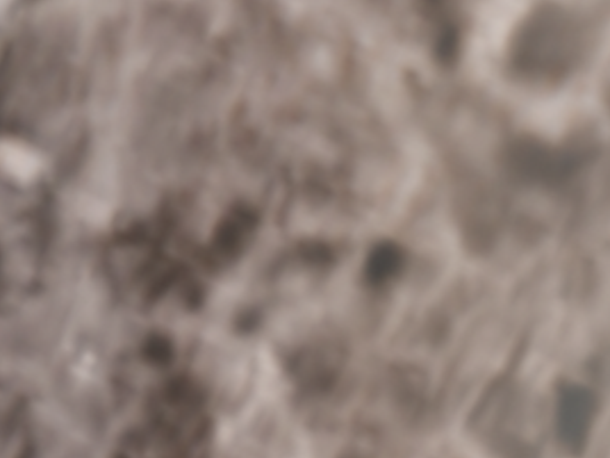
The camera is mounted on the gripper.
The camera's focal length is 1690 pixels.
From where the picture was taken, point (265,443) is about five inches away.
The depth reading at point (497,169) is five inches.
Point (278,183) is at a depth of five inches.
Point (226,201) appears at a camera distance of five inches.
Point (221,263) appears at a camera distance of five inches.
